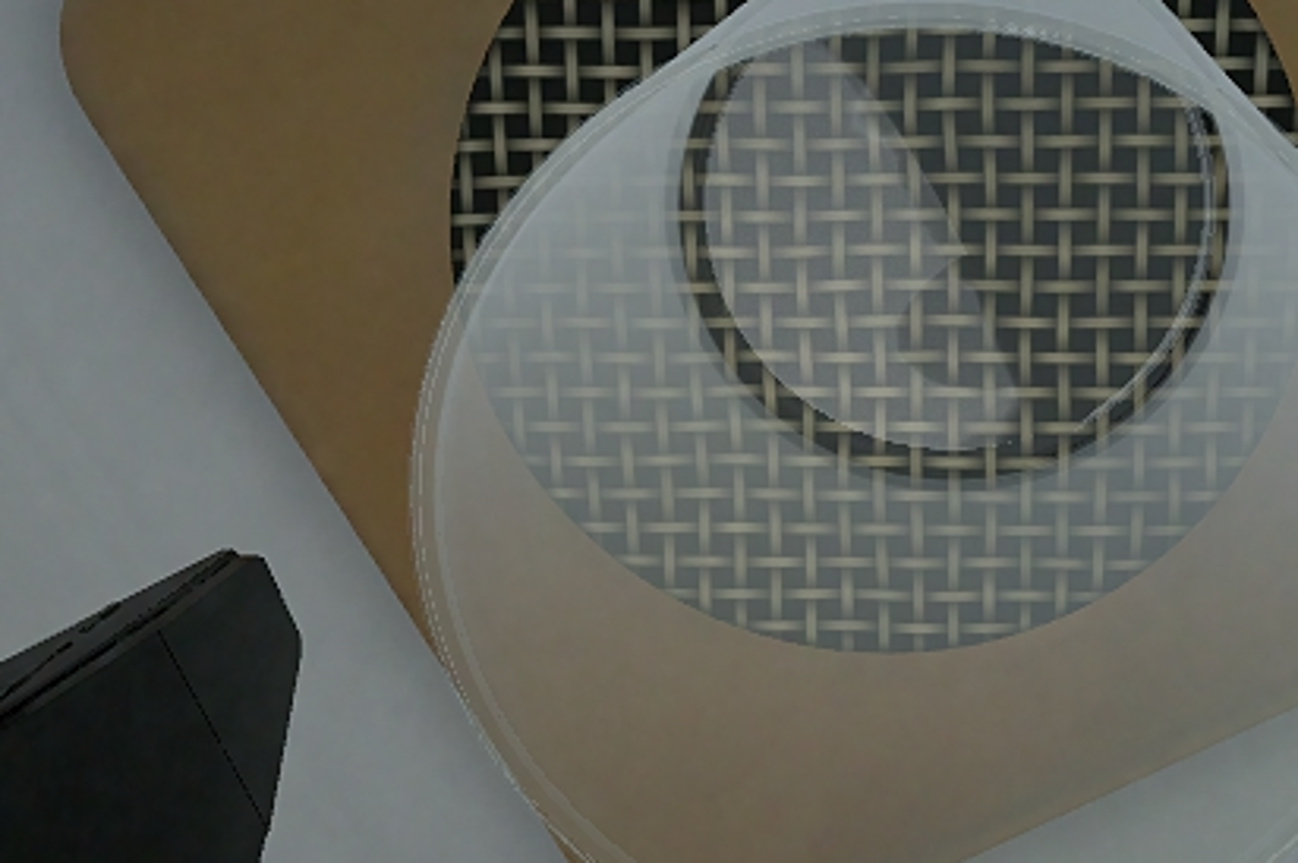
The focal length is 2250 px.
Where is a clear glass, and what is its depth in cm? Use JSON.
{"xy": [877, 291], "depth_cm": 26.1}
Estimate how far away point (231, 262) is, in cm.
26.9
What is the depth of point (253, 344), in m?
0.27
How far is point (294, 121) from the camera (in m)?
0.26
